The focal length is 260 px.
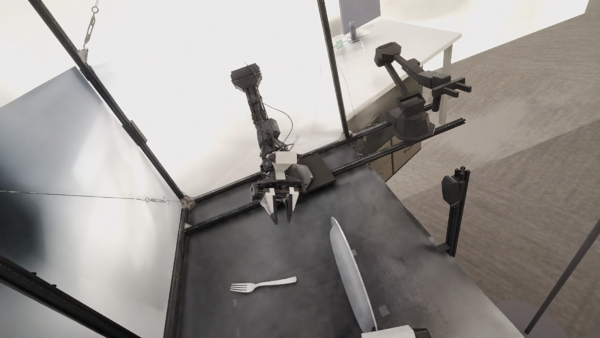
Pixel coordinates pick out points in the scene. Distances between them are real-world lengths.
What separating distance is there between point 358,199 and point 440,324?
419mm

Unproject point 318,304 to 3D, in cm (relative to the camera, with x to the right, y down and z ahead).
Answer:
(4.7, 34.2, 66.5)

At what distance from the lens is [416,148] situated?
2.047 meters

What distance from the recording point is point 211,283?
0.795m

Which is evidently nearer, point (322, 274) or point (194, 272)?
point (322, 274)

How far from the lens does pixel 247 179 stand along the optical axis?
3.681ft

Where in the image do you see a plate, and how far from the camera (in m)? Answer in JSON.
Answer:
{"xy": [343, 255], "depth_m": 0.485}

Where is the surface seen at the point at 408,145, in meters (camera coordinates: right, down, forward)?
(0.429, -0.094, 1.038)

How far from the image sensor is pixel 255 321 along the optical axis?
67.3 cm

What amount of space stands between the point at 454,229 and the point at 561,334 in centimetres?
93.7

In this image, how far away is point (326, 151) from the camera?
1.161 m

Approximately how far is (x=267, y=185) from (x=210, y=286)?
14.29 inches

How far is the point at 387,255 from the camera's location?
2.353 feet

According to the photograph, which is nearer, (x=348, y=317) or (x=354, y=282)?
(x=354, y=282)

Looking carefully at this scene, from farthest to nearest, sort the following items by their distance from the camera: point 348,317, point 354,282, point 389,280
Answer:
1. point 389,280
2. point 348,317
3. point 354,282

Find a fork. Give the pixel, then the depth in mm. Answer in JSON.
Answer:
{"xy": [252, 286], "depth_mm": 746}

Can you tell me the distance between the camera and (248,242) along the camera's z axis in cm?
88.1

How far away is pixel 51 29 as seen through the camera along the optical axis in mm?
684

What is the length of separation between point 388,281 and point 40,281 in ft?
2.267
